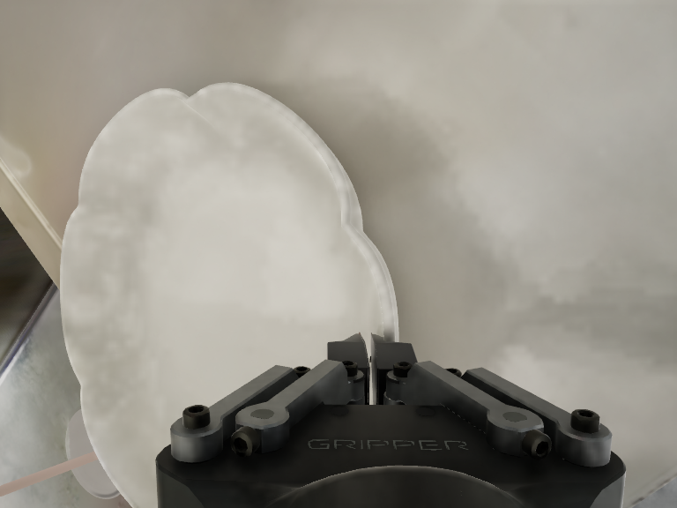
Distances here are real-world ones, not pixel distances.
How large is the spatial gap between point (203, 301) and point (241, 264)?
0.115 feet

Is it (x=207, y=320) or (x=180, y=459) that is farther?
(x=207, y=320)

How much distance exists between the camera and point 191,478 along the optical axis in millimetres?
109

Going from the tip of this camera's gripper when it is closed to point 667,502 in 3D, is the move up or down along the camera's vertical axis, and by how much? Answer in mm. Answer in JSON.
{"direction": "down", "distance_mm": 263}

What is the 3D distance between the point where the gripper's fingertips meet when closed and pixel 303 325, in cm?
4.5

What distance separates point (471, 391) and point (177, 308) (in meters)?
0.220

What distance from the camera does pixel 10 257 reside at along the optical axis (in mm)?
599

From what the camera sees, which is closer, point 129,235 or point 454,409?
point 454,409

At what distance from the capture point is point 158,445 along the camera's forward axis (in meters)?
0.312

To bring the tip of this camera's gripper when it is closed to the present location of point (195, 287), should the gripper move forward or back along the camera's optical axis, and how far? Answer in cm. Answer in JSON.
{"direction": "forward", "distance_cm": 7.8}

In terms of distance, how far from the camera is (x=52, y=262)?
372 mm

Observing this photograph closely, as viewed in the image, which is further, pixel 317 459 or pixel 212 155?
pixel 212 155

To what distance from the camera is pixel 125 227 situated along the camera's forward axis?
0.321 metres

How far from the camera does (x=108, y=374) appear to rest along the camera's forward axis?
1.057 feet

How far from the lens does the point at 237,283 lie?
0.963ft

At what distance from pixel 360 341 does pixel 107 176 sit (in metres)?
0.179

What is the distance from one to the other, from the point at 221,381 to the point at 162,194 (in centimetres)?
10.3

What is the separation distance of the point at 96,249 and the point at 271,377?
21.9 centimetres

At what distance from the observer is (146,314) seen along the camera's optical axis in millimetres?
334

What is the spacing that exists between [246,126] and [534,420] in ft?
0.614

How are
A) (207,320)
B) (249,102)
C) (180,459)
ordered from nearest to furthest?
(180,459) → (249,102) → (207,320)

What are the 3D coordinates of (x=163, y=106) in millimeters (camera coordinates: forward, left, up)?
(270, 80, 68)

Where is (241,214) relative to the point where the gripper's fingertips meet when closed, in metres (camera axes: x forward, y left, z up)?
(0.055, 0.058, 0.052)

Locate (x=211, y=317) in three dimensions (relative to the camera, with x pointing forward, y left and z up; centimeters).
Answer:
(30.6, 6.6, -3.3)

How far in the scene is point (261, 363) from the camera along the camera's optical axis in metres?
0.287

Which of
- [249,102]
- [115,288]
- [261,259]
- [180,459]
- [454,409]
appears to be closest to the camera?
[180,459]

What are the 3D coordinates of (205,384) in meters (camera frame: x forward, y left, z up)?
(0.310, 0.070, -0.069)
